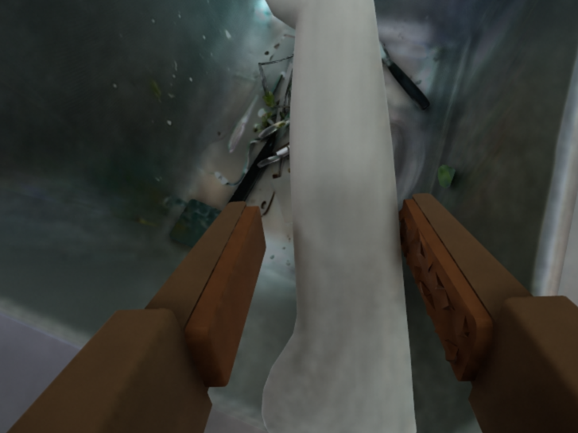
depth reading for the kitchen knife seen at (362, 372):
5.2 cm.
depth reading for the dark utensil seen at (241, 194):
46.2 cm.
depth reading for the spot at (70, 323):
17.3 cm.
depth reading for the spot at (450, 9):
39.6 cm.
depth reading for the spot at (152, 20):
35.0 cm.
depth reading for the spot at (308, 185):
6.2 cm.
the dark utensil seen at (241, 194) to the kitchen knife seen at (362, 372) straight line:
42.4 cm.
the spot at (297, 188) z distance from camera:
6.4 cm.
